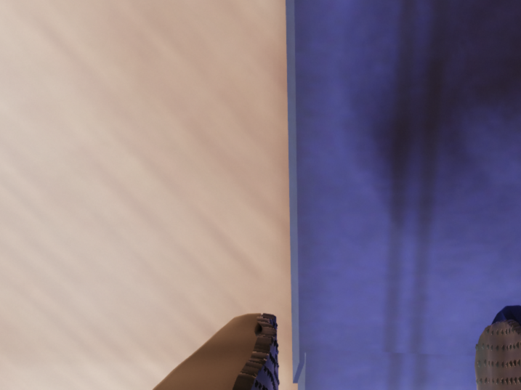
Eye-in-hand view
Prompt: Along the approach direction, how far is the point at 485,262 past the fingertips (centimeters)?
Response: 2.7 centimeters.

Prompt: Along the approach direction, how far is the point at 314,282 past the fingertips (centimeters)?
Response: 2.7 centimeters.

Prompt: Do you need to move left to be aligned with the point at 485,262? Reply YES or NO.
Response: NO.

